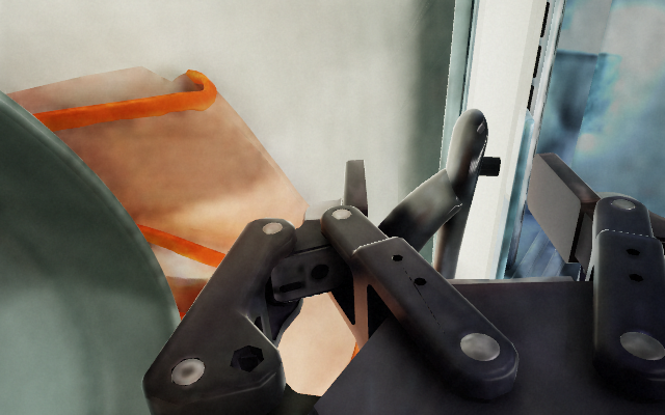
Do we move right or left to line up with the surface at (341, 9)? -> left
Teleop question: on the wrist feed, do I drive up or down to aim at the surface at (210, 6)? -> up
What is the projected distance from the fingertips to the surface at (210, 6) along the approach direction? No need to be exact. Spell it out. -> one centimetre
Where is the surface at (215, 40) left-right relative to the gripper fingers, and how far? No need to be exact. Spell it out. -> left: eight centimetres
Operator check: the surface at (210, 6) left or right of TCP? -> left
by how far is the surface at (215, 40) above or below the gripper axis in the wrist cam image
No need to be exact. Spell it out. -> up: five centimetres
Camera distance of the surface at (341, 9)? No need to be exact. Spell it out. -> twenty-one centimetres
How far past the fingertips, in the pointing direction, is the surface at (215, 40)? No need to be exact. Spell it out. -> one centimetre
